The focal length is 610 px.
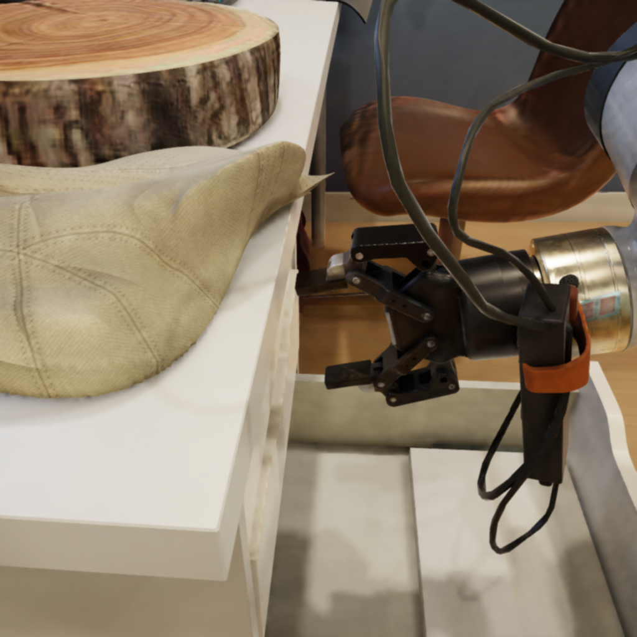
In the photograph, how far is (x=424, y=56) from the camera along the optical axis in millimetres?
1630

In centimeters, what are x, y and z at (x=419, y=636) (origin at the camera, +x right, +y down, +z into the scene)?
(9.6, 30.1, 57.6)

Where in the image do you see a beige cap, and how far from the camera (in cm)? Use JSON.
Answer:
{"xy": [123, 311], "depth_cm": 25.8}

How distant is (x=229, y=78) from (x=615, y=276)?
30.4 cm

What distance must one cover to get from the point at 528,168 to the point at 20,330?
1.027m

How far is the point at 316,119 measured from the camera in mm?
595

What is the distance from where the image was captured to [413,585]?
0.616 meters

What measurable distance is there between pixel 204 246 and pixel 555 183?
0.903 metres

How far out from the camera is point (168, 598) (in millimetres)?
369

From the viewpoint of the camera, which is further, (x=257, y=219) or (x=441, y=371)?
(x=441, y=371)

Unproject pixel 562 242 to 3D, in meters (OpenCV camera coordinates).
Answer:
(0.164, -0.051, 0.410)

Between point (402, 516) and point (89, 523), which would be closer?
point (89, 523)

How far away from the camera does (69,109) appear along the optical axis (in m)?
0.396

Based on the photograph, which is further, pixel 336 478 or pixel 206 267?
pixel 336 478

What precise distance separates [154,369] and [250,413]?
46 millimetres

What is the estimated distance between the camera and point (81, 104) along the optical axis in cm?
39.7

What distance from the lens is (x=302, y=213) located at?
177.3cm

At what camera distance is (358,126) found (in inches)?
48.68
